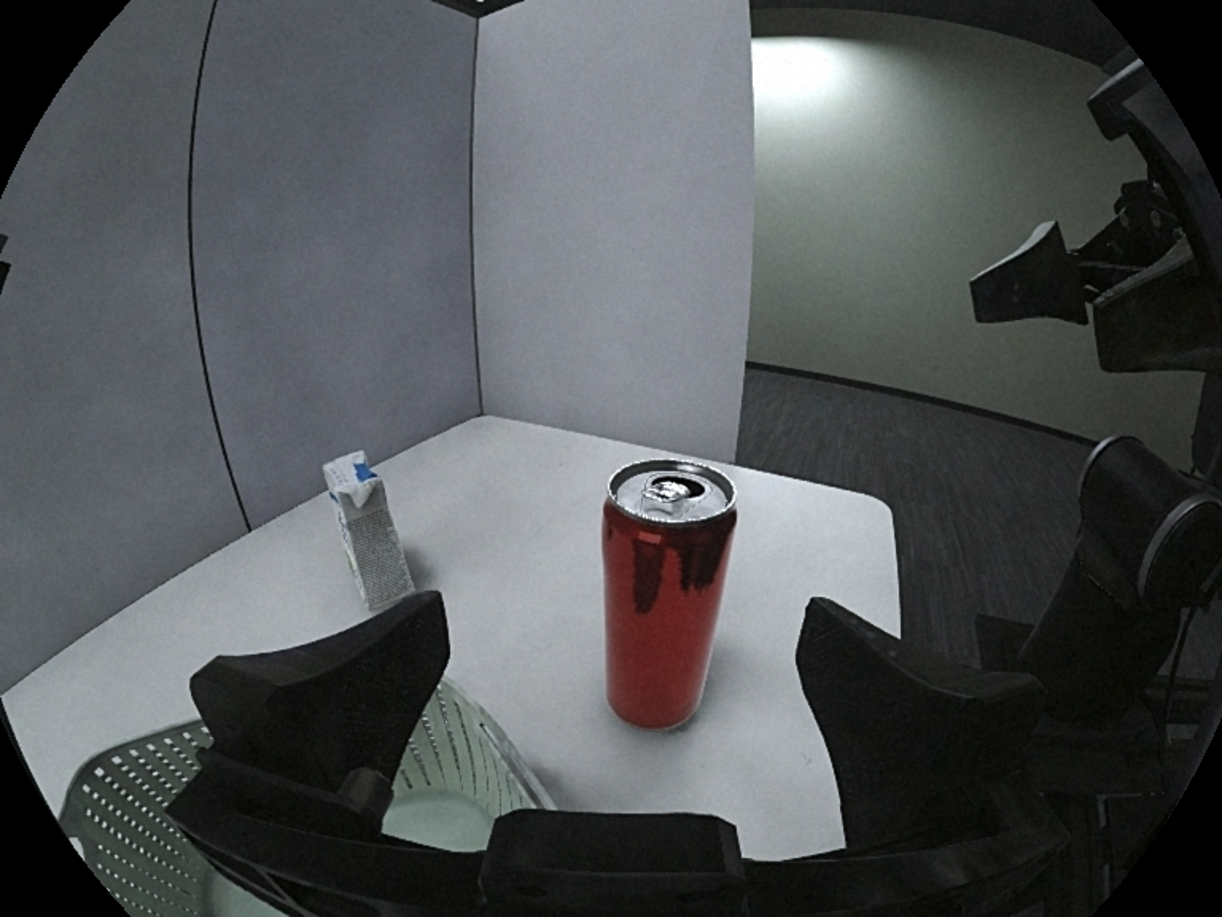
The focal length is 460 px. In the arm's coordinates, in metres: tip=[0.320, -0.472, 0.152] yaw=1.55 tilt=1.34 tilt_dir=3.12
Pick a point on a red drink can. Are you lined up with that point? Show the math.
Red drink can: at (643, 529)
Going straight down, the gripper lands at: (617, 814)
Gap right in the picture ≈ 0.006 m
Gap up in the picture ≈ 0.055 m
Picture right, in the arm's axes = (cos(yaw), sin(yaw)) = (cos(1.55), sin(1.55)) = (0.021, 1.000)
Picture up, in the arm's axes = (-sin(yaw), cos(yaw)) = (-1.000, 0.021)
Move = gap right × picture right + gap up × picture up = 0.006 × (0.021, 1.000) + 0.055 × (-1.000, 0.021) = (-0.055, 0.007) m
Target = tip + move = (0.320, -0.472) + (-0.055, 0.007) = (0.265, -0.465) m
Length of the move = √((-0.055)² + 0.007²) = 0.055 m
Lined up (within 0.02 m)? 0.055 ≥ 0.02, so no
